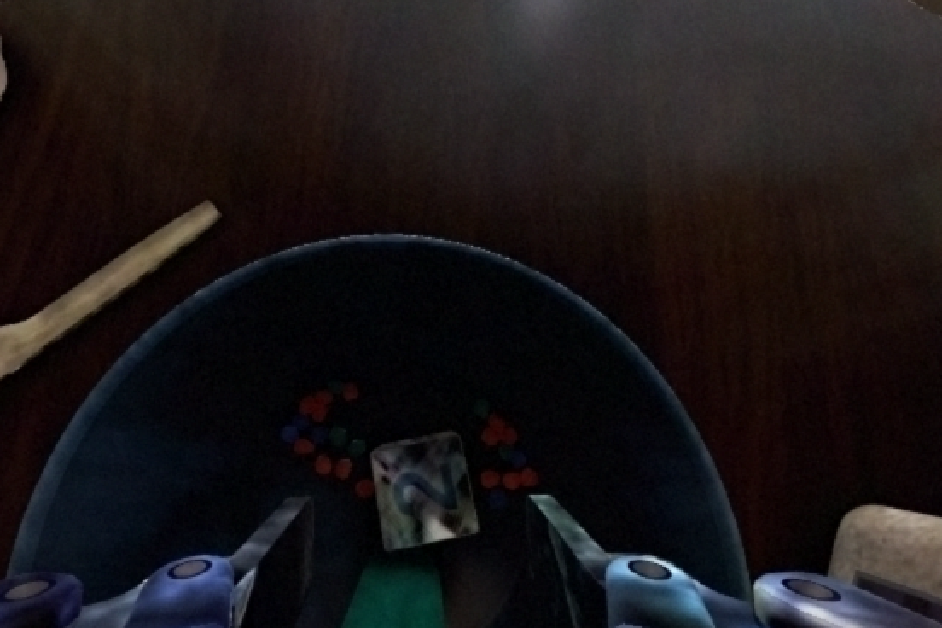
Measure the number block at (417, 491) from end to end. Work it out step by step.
Actual size: about 3.0 cm
Opposite edges: (377, 499), (469, 481)
Apparent size = sqrt((469 - 377)^2 + (499 - 481)^2) = 94 px
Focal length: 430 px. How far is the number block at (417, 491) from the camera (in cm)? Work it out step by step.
Distance from the camera = focal length * actual size / apparent size = 430 * 3.0 / 94 = 13.7 cm
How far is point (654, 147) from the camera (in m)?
0.20
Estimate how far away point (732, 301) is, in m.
0.18
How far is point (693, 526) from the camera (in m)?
0.11
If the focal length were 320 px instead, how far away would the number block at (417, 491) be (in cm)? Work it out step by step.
Distance from the camera = focal length * actual size / apparent size = 320 * 3.0 / 94 = 10.2 cm
